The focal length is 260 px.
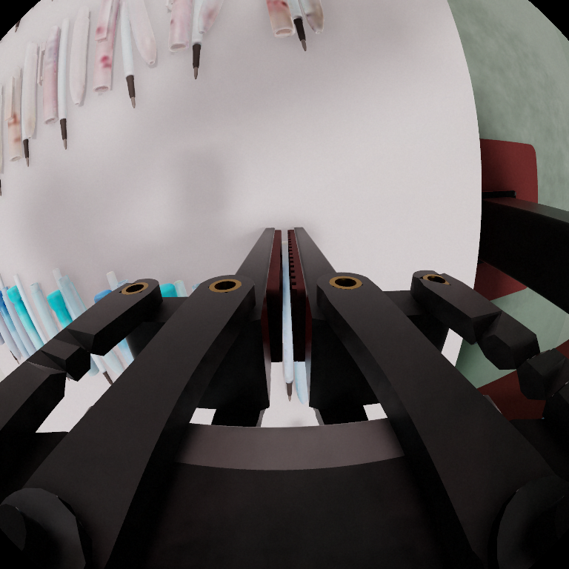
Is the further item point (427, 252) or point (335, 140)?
point (427, 252)

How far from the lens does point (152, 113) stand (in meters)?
0.100

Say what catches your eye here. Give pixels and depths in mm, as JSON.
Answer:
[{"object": "pen refill", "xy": [126, 47], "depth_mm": 78}]

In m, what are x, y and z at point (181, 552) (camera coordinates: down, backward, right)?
(0.020, -0.011, -0.008)

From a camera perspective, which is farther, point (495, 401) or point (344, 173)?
point (495, 401)

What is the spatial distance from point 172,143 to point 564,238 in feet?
1.795

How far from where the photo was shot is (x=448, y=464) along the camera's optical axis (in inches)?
0.53

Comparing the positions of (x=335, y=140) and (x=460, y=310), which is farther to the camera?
(x=335, y=140)

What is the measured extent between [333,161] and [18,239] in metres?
0.233

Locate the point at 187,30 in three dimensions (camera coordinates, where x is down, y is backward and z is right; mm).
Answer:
(-126, -77, -48)

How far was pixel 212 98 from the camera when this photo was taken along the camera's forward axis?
0.099 m

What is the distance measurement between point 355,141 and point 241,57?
0.234 feet

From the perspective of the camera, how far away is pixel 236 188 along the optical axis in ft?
0.387

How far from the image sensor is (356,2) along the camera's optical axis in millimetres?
74

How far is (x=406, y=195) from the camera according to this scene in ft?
0.388

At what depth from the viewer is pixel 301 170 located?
0.115 metres

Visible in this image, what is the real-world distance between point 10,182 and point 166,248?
157 millimetres

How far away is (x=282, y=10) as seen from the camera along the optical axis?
0.072m
